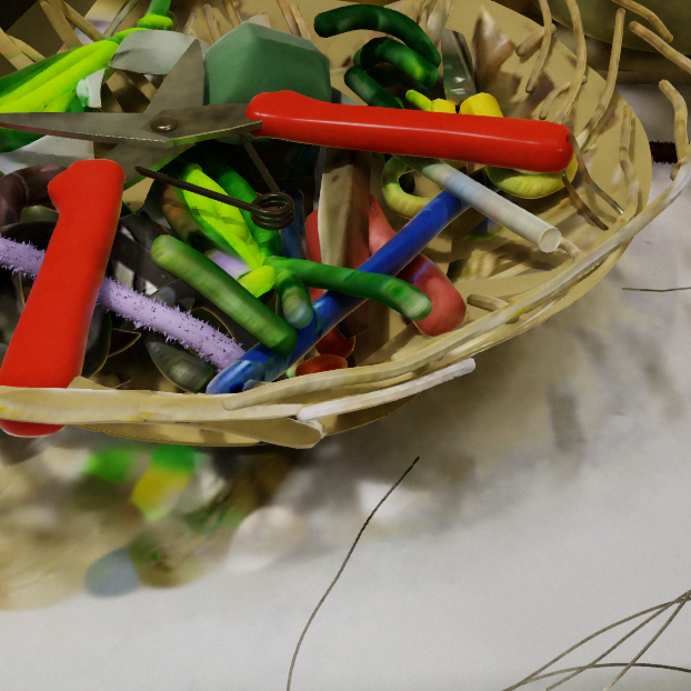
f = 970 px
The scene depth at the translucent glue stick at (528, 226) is 25.6 centimeters.
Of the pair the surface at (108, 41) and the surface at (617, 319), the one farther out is the surface at (108, 41).
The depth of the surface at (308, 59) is 33.4 centimeters.
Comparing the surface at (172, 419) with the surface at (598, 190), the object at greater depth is the surface at (598, 190).
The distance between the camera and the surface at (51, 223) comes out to 27.8 centimeters.
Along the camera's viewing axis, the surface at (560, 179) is 28.7 centimeters out.
